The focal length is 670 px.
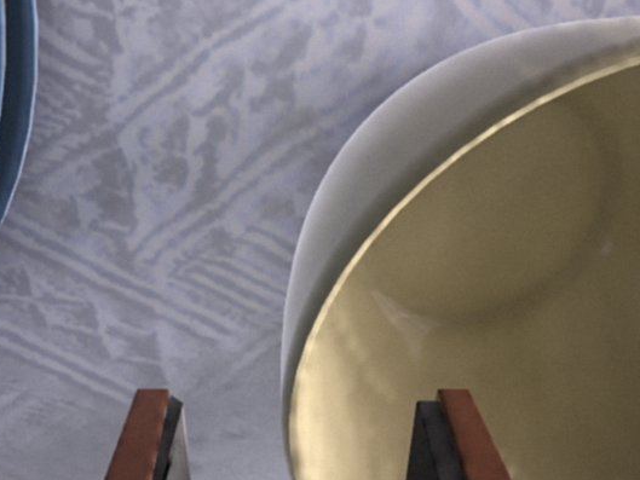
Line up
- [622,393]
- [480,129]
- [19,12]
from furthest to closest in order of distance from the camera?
[622,393]
[19,12]
[480,129]

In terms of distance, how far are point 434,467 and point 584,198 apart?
0.111 meters

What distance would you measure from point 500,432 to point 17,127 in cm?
13.3

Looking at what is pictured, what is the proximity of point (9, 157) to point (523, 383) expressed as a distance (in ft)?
0.446

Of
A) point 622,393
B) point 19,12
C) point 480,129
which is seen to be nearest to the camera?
point 480,129

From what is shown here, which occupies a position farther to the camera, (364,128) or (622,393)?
(622,393)

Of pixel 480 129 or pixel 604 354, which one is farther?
pixel 604 354

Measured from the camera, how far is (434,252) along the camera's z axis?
0.173 metres

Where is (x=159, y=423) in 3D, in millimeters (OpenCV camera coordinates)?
(-20, 23, 85)

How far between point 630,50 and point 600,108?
77 mm

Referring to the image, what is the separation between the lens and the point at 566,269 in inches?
7.23

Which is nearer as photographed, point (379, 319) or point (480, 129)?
point (480, 129)

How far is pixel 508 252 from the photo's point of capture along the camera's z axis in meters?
0.178

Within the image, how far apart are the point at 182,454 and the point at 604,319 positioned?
12.9 centimetres

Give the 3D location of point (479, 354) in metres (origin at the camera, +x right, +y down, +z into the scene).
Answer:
(0.042, 0.030, 0.183)

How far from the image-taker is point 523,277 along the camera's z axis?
183 mm

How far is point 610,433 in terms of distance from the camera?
169mm

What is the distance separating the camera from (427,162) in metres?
0.088

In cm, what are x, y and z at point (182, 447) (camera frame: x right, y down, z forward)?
(-1.8, 2.7, 8.9)

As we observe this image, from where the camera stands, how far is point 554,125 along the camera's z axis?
161mm

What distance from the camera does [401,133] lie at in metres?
0.101

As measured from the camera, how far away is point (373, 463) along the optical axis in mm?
150

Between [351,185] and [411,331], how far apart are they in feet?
0.278
